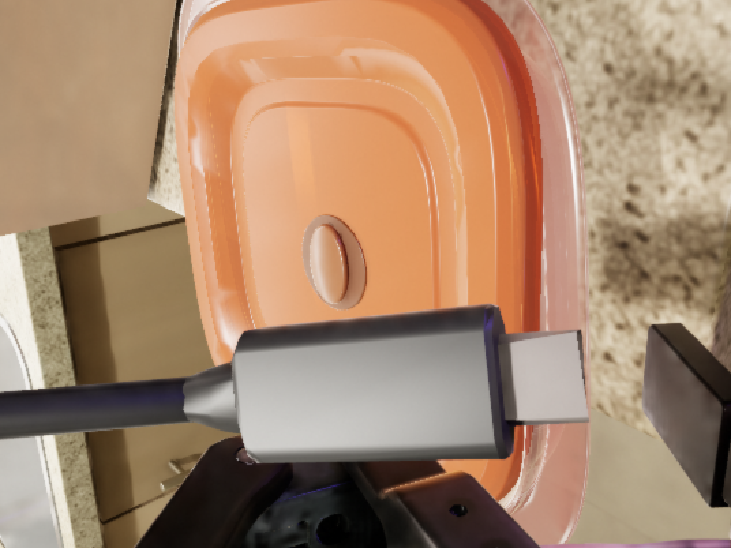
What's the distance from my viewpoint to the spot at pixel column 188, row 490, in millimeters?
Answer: roughly 106mm
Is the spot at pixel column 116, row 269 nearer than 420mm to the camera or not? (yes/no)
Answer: no
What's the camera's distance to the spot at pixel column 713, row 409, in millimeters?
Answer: roughly 131mm
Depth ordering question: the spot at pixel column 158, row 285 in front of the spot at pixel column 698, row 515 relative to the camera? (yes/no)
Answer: yes
